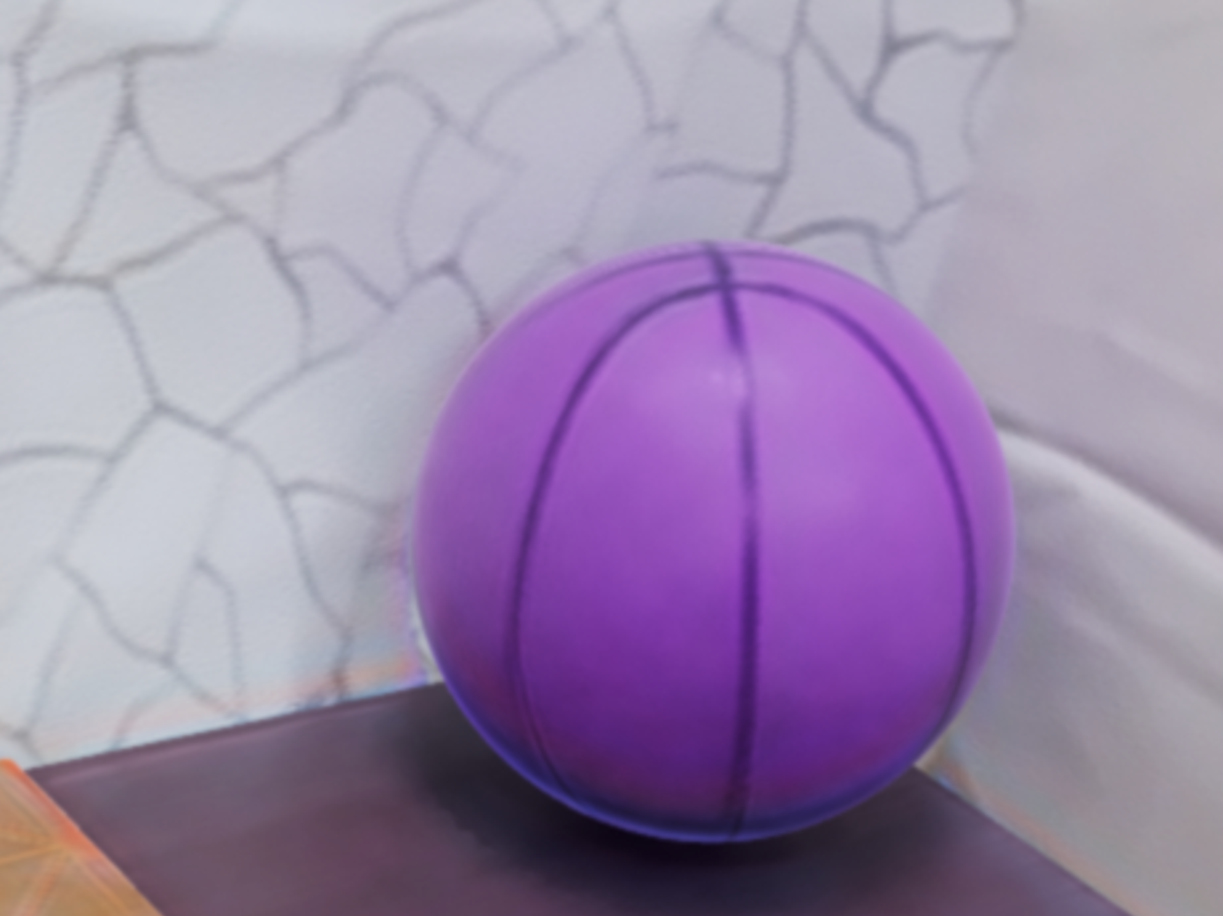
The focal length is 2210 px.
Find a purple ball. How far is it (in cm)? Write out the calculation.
Pixel: (775, 582)
Edges: (409, 540), (1015, 540)
Size in the image = 1015 - 409 = 606 px
Real size ~ 12.9 cm
Depth = focal length * real size / size in the image = 2210 * 12.9 / 606 = 47.0 cm
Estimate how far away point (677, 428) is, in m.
0.438
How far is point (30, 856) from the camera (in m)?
0.464
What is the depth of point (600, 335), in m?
0.453
